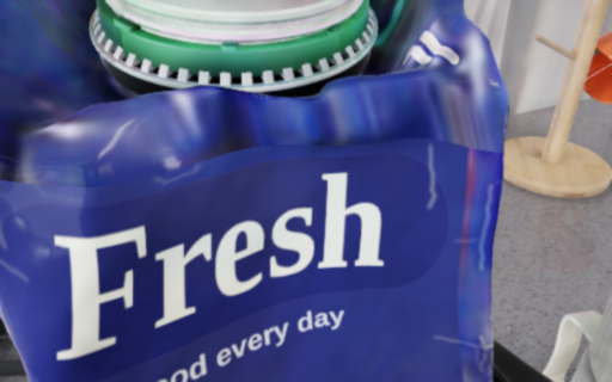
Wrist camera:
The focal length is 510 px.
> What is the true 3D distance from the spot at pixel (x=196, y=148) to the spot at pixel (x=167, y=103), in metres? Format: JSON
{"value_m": 0.005}
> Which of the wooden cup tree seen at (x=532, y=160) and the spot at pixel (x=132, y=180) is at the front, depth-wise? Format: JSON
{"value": "spot at pixel (x=132, y=180)"}
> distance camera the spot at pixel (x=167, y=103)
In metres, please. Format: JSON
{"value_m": 0.048}
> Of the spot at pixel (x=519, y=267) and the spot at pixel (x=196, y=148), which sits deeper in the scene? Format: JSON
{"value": "spot at pixel (x=519, y=267)"}
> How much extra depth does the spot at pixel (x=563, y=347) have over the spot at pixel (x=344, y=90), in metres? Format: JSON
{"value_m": 0.265}
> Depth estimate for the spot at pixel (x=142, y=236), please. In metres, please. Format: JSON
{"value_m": 0.048}
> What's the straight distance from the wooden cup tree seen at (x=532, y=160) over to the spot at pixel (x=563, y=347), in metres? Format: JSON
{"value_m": 0.340}
